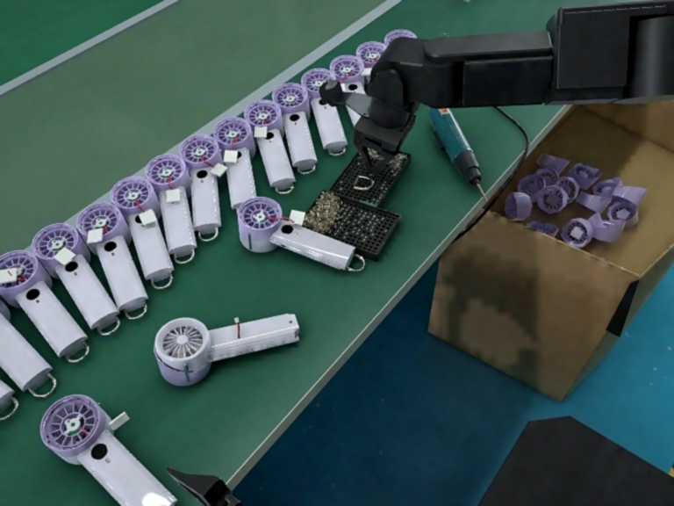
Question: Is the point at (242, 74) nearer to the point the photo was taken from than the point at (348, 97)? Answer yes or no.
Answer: No

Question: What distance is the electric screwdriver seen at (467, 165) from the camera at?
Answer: 88.9 cm

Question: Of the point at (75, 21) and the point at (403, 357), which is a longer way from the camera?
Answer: The point at (403, 357)

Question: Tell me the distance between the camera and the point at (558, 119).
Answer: 103.1 cm

